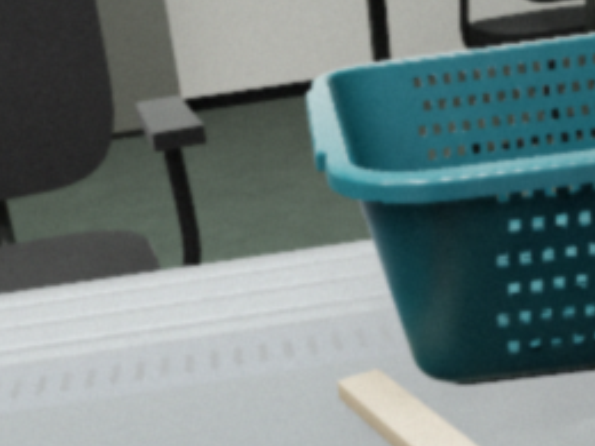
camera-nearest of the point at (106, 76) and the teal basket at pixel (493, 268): The teal basket at pixel (493, 268)
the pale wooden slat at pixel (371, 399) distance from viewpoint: 36.1 centimetres
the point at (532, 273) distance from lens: 34.7 centimetres
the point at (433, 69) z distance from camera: 53.2 centimetres
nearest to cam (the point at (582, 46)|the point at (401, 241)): The point at (401, 241)
